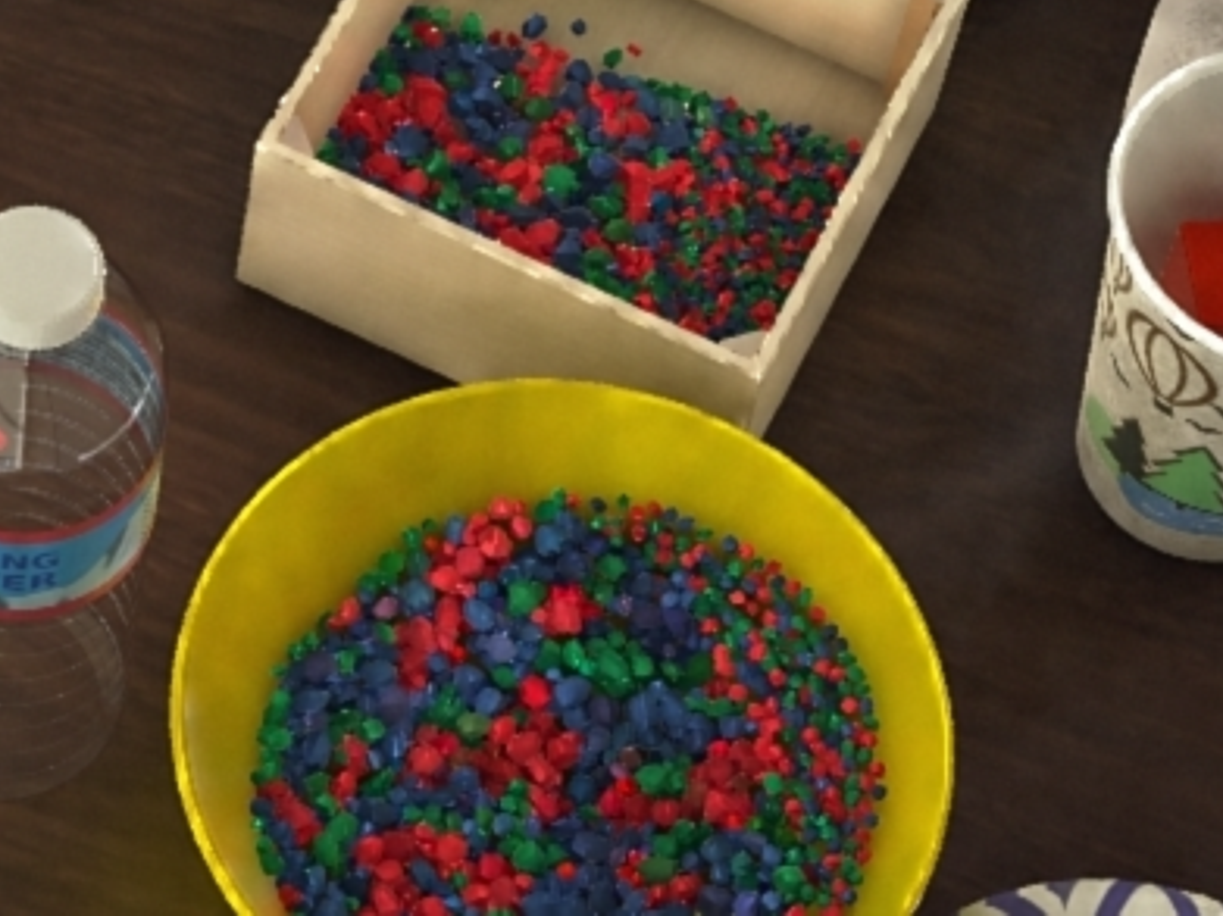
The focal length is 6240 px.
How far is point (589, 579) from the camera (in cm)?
144.6
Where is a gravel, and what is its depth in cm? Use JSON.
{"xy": [670, 123], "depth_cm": 154.6}
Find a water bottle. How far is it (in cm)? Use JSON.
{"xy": [7, 454], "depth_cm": 130.1}
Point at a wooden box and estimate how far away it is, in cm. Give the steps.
Pixel: (749, 1)
Edge pixels: (341, 1), (863, 243)
Apparent span = √((863 − 341)² + (243 − 1)²) = 575 px
Physical span ≈ 13.8 cm
Depth = focal length × physical span ÷ apparent span = 6240 × 13.8 ÷ 575 = 149.8 cm
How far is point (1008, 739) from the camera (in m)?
1.47
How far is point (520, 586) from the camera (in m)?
1.44
